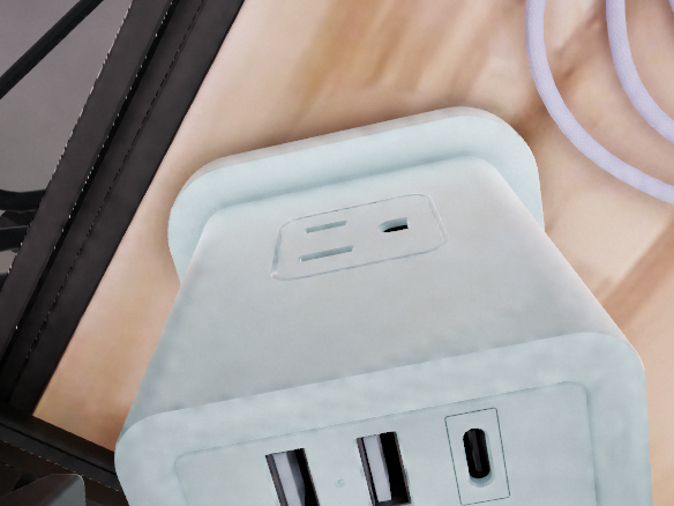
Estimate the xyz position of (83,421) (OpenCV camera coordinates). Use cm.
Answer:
(-6.6, 4.4, 19.4)

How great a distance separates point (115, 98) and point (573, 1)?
0.323 feet

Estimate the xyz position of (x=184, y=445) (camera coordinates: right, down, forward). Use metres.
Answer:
(-0.019, 0.024, 0.091)

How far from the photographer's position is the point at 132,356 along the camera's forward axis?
187 millimetres

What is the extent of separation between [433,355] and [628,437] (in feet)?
0.087

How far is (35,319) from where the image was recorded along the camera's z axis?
189 mm

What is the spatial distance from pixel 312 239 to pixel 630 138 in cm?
8.3

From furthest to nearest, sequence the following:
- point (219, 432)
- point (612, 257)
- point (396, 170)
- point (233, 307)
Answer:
point (612, 257)
point (396, 170)
point (233, 307)
point (219, 432)

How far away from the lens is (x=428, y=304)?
10.0 centimetres

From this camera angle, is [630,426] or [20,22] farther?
[20,22]

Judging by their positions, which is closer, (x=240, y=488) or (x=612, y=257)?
(x=240, y=488)

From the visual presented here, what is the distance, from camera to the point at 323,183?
15.8 centimetres

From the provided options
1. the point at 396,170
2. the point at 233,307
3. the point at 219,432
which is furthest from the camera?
the point at 396,170

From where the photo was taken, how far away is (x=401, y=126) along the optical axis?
15.7cm

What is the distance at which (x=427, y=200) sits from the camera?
0.447ft

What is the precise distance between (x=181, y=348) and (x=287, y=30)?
82 mm

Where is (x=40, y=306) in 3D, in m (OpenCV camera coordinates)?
(-0.075, 0.014, 0.188)

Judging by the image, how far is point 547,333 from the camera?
87 mm

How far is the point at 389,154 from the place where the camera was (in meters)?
0.157

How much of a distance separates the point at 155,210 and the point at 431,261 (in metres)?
0.083

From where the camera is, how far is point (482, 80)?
0.163 meters

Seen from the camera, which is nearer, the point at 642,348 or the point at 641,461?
the point at 641,461

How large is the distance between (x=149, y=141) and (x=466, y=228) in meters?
0.080
